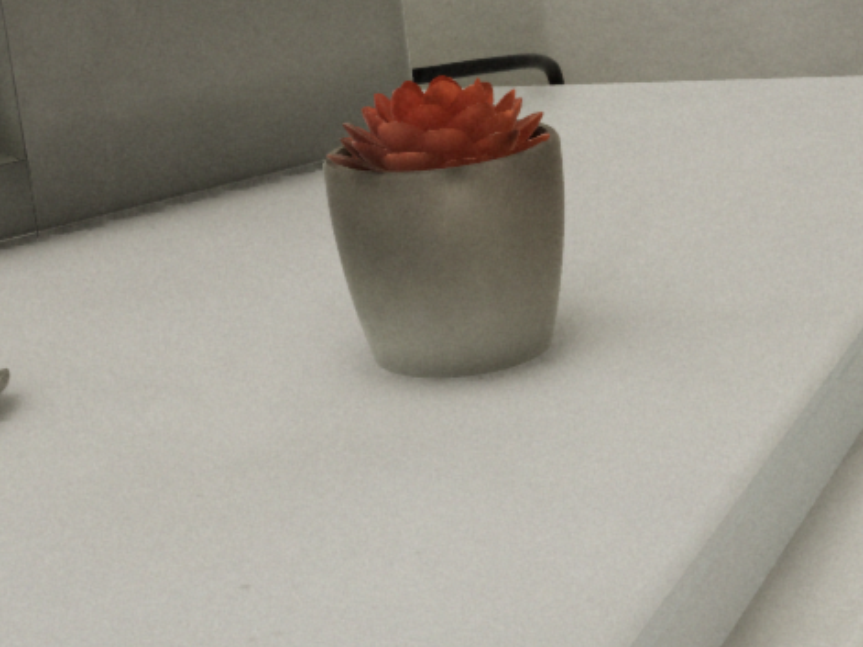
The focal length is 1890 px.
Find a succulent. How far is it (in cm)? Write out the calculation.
Pixel: (451, 222)
Edge pixels: (432, 79), (469, 375)
Apparent size = √((469 − 432)² + (375 − 79)²) = 298 px
True size ≈ 7.4 cm
Distance from the camera = focal length × true size ÷ apparent size = 1890 × 7.4 ÷ 298 = 46.9 cm
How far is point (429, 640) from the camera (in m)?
0.338
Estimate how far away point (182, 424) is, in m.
0.468
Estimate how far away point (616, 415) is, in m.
0.434
